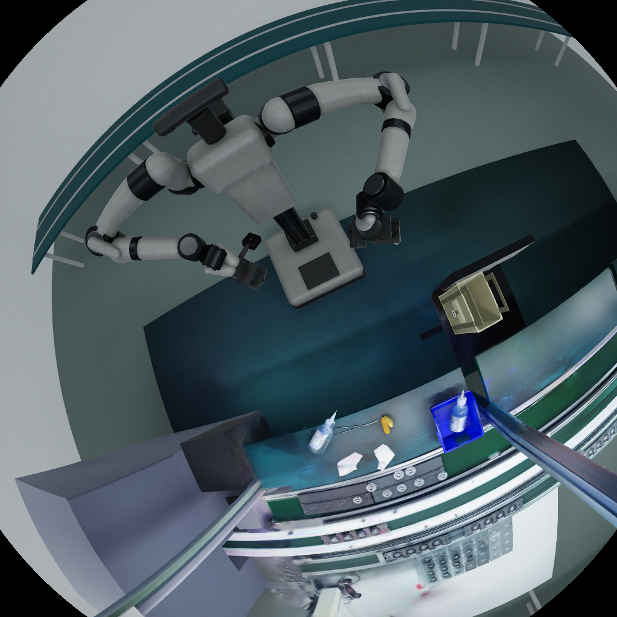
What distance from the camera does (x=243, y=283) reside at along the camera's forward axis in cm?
70.9

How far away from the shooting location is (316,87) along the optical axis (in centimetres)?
40.5

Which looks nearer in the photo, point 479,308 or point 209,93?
point 209,93

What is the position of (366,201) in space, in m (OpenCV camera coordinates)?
(0.119, -0.218, 0.494)

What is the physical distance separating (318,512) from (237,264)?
0.92 meters

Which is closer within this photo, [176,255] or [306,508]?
[176,255]

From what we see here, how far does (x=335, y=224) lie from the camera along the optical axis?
1.48 metres

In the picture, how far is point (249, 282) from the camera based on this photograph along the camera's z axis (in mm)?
707

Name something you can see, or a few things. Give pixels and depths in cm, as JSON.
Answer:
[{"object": "dark jig plate", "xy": [436, 467], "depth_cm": 70.6}, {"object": "beige open-top container", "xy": [473, 313], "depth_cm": 96.9}, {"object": "blue bottle", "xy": [457, 427], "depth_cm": 67.0}]

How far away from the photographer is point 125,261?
22.22 inches

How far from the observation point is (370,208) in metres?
0.49

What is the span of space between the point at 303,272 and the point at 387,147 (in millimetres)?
1071

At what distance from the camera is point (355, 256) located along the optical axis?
1.44 metres

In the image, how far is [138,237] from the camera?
55.7 cm

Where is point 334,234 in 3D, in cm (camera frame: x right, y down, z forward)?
(14.9, -43.3, 147.5)

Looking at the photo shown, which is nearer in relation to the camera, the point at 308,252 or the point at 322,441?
the point at 322,441

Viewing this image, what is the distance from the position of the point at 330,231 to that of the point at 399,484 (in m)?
1.31

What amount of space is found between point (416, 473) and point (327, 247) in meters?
1.22
